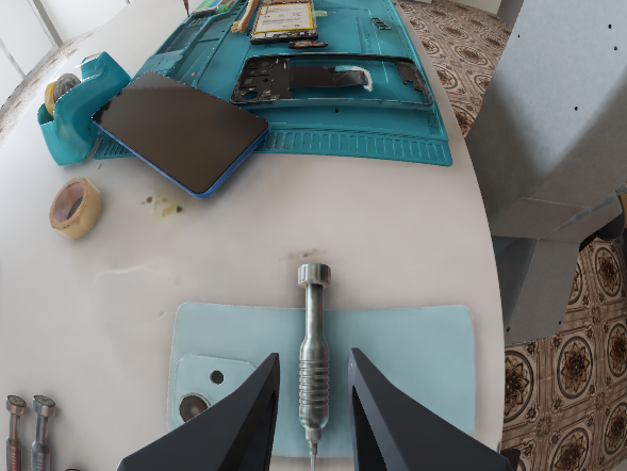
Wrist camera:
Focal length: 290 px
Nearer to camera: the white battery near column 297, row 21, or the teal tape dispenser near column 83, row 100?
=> The teal tape dispenser
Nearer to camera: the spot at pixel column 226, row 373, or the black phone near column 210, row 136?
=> The spot at pixel column 226, row 373
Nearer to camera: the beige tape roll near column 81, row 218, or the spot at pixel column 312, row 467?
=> The spot at pixel column 312, row 467
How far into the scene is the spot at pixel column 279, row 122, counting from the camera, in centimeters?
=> 20.1cm
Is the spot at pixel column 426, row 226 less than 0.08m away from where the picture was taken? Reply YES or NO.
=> NO
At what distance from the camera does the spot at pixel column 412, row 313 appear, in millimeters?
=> 142mm
